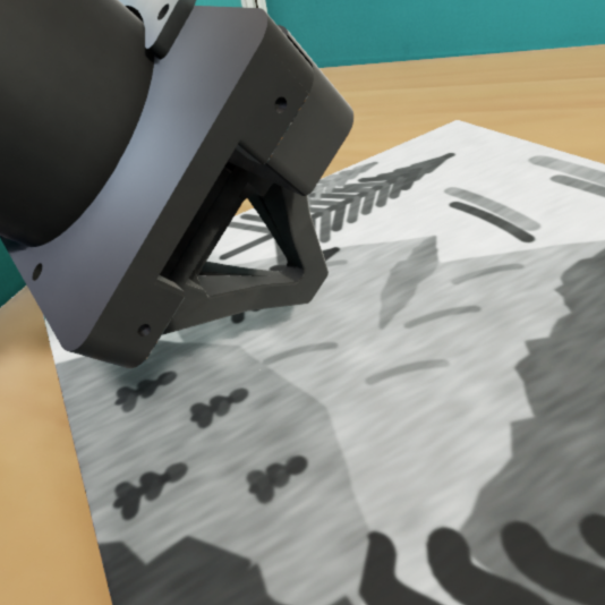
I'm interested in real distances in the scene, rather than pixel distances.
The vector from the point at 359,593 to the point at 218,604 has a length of 0.039 meters.
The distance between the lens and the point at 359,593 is 0.132 meters.
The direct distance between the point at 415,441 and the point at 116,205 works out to 0.124 meters.
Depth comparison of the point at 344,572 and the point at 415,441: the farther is the point at 415,441.
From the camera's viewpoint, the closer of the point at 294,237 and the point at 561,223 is the point at 294,237.
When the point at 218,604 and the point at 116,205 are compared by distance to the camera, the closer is the point at 116,205.
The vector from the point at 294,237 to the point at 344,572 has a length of 0.099 meters.
